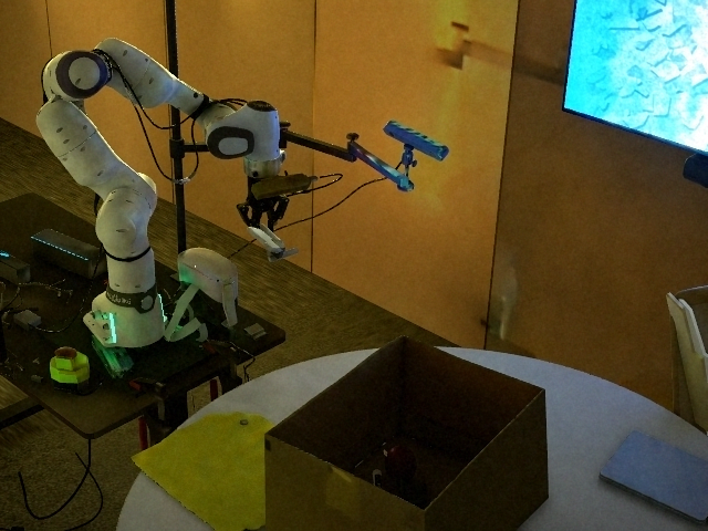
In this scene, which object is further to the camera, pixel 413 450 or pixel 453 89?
pixel 453 89

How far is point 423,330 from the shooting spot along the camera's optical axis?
4.409 meters

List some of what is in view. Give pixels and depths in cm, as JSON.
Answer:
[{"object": "long rectangular box", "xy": [62, 250], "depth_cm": 320.1}, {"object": "lime-green container", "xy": [68, 364], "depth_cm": 268.2}, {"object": "white grey assembly", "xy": [262, 232], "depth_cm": 286.7}, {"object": "white vr headset", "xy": [197, 269], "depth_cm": 281.7}, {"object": "laptop", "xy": [642, 462], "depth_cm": 254.8}]

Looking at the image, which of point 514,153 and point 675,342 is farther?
point 514,153

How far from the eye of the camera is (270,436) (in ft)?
7.177

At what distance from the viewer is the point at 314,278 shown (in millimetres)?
4736

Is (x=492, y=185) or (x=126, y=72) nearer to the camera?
(x=126, y=72)

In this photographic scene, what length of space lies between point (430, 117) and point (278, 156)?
1315 mm

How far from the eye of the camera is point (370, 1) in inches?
159.25

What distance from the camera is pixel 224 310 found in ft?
9.347

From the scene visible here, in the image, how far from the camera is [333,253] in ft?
15.202

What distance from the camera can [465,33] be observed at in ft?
12.473

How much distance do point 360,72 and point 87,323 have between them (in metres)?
1.709

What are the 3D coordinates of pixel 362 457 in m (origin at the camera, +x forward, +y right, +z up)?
(2.546, 0.018, -0.420)

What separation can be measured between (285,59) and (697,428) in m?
2.308

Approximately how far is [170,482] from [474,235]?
6.206 ft

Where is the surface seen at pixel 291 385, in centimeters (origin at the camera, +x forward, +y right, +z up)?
(279.6, -15.0, -28.9)

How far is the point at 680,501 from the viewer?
7.996 feet
